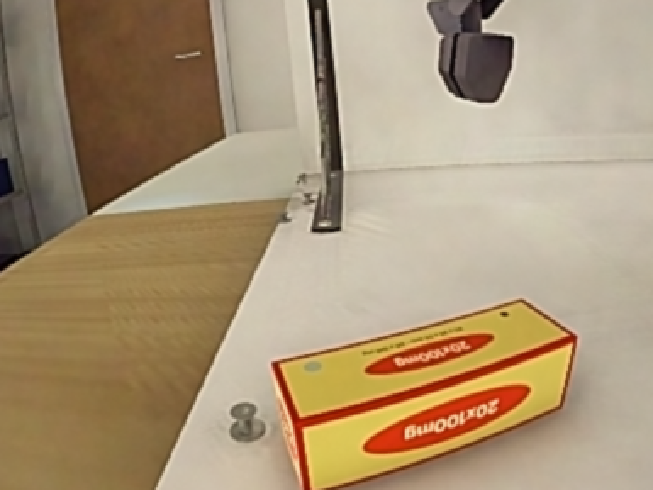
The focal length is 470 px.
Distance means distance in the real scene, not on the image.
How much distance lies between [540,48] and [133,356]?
0.45m

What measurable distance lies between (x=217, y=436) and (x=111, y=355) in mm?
107

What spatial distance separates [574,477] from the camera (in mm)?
101

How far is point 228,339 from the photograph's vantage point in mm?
185

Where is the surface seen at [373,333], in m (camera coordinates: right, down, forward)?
(0.019, 0.034, 0.182)

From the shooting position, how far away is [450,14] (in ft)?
0.63

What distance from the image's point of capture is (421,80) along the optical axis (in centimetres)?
44.0

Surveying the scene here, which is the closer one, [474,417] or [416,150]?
[474,417]

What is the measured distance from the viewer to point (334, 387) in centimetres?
11.0

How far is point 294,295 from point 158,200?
1.158 ft

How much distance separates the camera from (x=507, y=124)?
0.45 m

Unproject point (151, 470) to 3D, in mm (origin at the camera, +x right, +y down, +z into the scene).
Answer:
(-58, 76, 139)

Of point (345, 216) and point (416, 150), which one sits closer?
point (345, 216)

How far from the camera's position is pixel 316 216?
1.076 ft

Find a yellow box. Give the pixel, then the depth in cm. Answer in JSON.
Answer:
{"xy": [433, 377], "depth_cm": 11.0}

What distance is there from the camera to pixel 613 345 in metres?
0.15

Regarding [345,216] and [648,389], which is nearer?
[648,389]

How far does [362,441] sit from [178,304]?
0.591 ft
